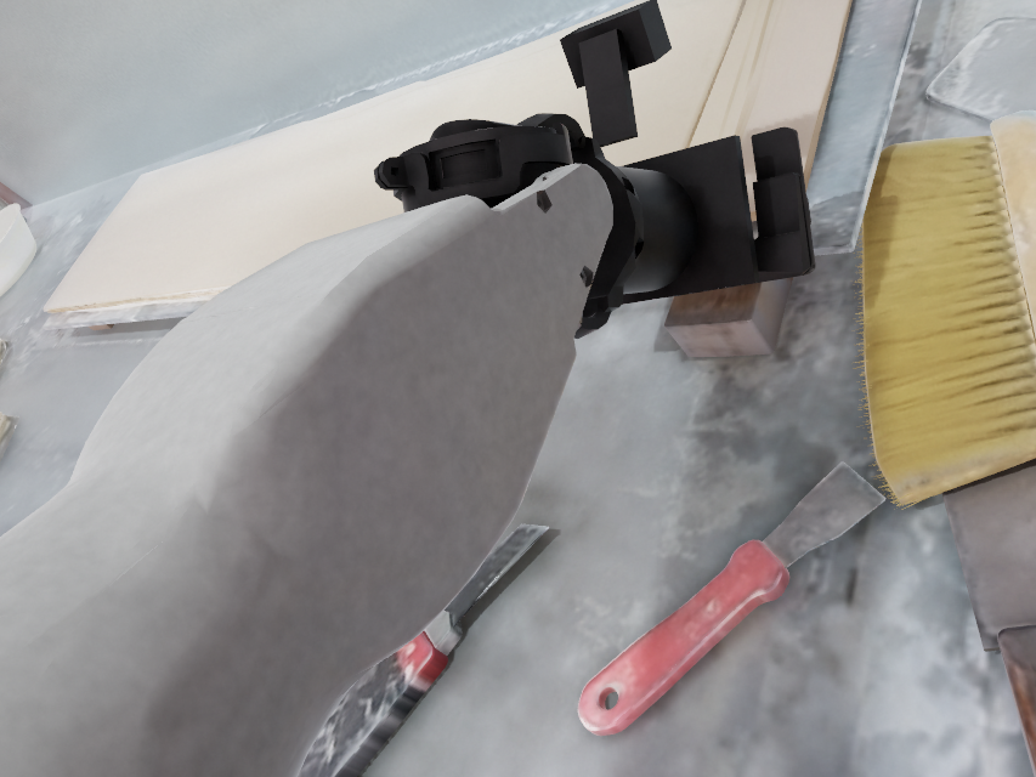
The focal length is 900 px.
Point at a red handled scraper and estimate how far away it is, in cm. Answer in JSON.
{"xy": [707, 618], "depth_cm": 41.9}
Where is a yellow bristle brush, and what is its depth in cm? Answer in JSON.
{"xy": [950, 338], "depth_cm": 41.1}
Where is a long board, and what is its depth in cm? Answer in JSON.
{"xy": [847, 135], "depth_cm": 50.1}
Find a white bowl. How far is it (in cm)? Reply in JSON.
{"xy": [4, 262], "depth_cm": 144.6}
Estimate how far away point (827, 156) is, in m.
0.501
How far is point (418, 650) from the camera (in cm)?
49.8
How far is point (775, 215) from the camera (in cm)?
41.1
